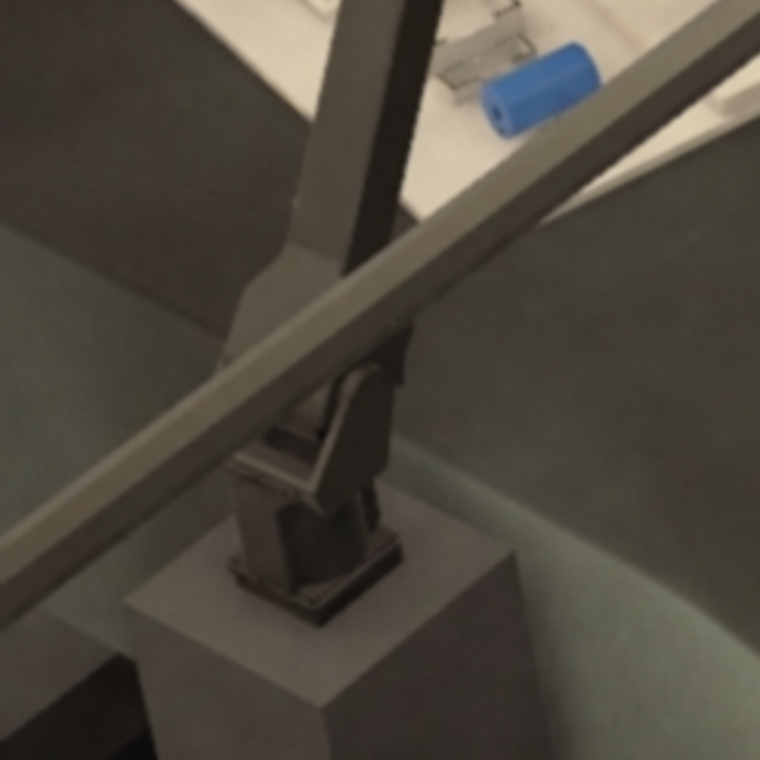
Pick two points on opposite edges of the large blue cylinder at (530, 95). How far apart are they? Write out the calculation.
Physical size ≈ 6.5 cm
Opposite edges: (488, 117), (595, 63)
Size in pixels = √((595 - 488)² + (117 - 63)²) = 120 px
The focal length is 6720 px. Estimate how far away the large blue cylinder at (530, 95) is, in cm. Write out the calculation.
Distance = focal length · physical size / size in pixels = 6720 · 6.5 / 120 = 364.0 cm
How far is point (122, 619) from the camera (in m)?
3.753
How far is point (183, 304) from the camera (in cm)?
355.1
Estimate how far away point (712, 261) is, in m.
3.531
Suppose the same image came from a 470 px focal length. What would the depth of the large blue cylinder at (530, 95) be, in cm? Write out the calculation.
Distance = focal length · physical size / size in pixels = 470 · 6.5 / 120 = 25.5 cm
